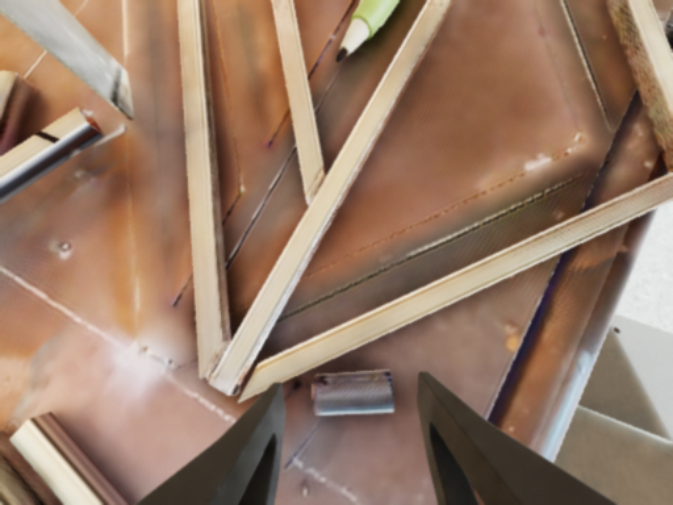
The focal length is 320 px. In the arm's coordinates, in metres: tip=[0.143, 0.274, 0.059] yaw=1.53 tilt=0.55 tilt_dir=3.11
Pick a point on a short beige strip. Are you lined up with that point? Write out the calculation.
Short beige strip: pixel (285, 33)
Spot straight below the gripper: (349, 367)
Offset right in the picture ≈ -0.029 m
Offset up in the picture ≈ 0.179 m
Picture right, in the arm's axes = (cos(yaw), sin(yaw)) = (cos(1.53), sin(1.53)) = (0.041, 0.999)
Picture up, in the arm's axes = (-sin(yaw), cos(yaw)) = (-0.999, 0.041)
Move = offset right × picture right + offset up × picture up = -0.029 × (0.041, 0.999) + 0.179 × (-0.999, 0.041) = (-0.180, -0.022) m
Target = tip + move = (0.143, 0.274) + (-0.180, -0.022) = (-0.037, 0.252) m
Length of the move = √((-0.180)² + (-0.022)²) = 0.181 m
Lined up (within 0.02 m)? 0.181 ≥ 0.02, so no
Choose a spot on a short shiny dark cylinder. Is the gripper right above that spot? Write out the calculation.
Short shiny dark cylinder: pixel (366, 392)
Spot straight below the gripper: (349, 367)
Offset right in the picture ≈ 0.006 m
Offset up in the picture ≈ -0.008 m
Picture right, in the arm's axes = (cos(yaw), sin(yaw)) = (cos(1.53), sin(1.53)) = (0.041, 0.999)
Picture up, in the arm's axes = (-sin(yaw), cos(yaw)) = (-0.999, 0.041)
Move = offset right × picture right + offset up × picture up = 0.006 × (0.041, 0.999) + (-0.008) × (-0.999, 0.041) = (0.008, 0.006) m
Target = tip + move = (0.143, 0.274) + (0.008, 0.006) = (0.151, 0.280) m
Length of the move = √(0.008² + 0.006²) = 0.010 m
Lined up (within 0.02 m)? 0.010 < 0.02, so yes
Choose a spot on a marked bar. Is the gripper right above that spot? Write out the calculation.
Marked bar: pixel (62, 147)
Spot straight below the gripper: (349, 367)
Offset right in the picture ≈ -0.140 m
Offset up in the picture ≈ 0.110 m
Picture right, in the arm's axes = (cos(yaw), sin(yaw)) = (cos(1.53), sin(1.53)) = (0.041, 0.999)
Picture up, in the arm's axes = (-sin(yaw), cos(yaw)) = (-0.999, 0.041)
Move = offset right × picture right + offset up × picture up = -0.140 × (0.041, 0.999) + 0.110 × (-0.999, 0.041) = (-0.116, -0.135) m
Target = tip + move = (0.143, 0.274) + (-0.116, -0.135) = (0.027, 0.139) m
Length of the move = √((-0.116)² + (-0.135)²) = 0.178 m
Lined up (within 0.02 m)? 0.178 ≥ 0.02, so no
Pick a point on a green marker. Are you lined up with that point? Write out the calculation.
Green marker: pixel (368, 20)
Spot straight below the gripper: (349, 367)
Offset right in the picture ≈ 0.017 m
Offset up in the picture ≈ 0.182 m
Picture right, in the arm's axes = (cos(yaw), sin(yaw)) = (cos(1.53), sin(1.53)) = (0.041, 0.999)
Picture up, in the arm's axes = (-sin(yaw), cos(yaw)) = (-0.999, 0.041)
Move = offset right × picture right + offset up × picture up = 0.017 × (0.041, 0.999) + 0.182 × (-0.999, 0.041) = (-0.181, 0.024) m
Target = tip + move = (0.143, 0.274) + (-0.181, 0.024) = (-0.038, 0.298) m
Length of the move = √((-0.181)² + 0.024²) = 0.183 m
Lined up (within 0.02 m)? 0.183 ≥ 0.02, so no
